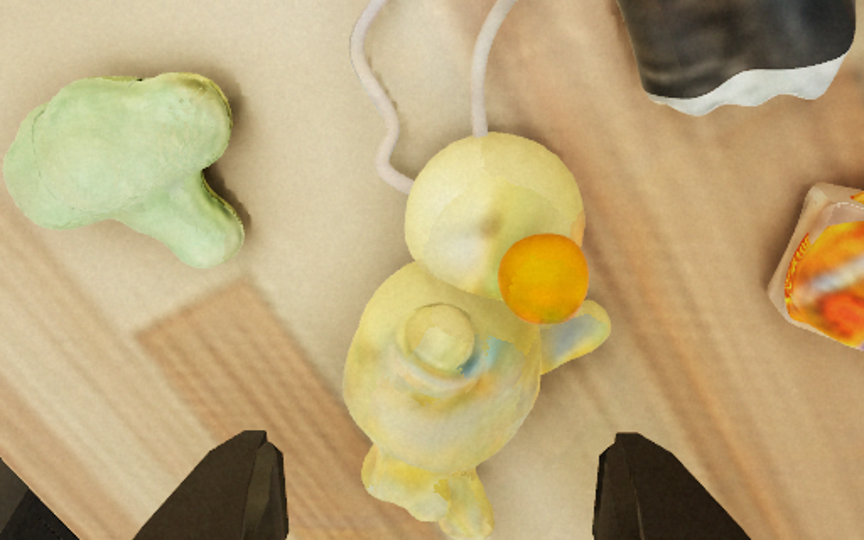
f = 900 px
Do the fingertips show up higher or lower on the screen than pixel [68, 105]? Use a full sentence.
The fingertips are lower in the frame.
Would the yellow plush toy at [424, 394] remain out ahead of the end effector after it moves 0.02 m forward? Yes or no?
No
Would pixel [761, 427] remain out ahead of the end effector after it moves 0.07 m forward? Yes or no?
No
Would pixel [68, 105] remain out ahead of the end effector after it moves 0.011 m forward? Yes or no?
Yes
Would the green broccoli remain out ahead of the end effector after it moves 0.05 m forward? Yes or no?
No
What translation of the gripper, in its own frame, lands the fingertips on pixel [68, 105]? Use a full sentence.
Move the gripper 0.059 m to the left, 0.053 m up and 0.026 m forward.
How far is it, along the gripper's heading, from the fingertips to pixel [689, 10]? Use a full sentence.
The remaining forward travel before the fingers are even with pixel [689, 10] is 0.015 m.
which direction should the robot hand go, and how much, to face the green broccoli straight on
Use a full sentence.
To point right at the green broccoli, I need to shift 0.048 m to the left and 0.041 m up.
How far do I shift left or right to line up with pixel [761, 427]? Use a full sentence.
Lining my fingers up with pixel [761, 427] takes a sideways move of 0.071 m to the right.
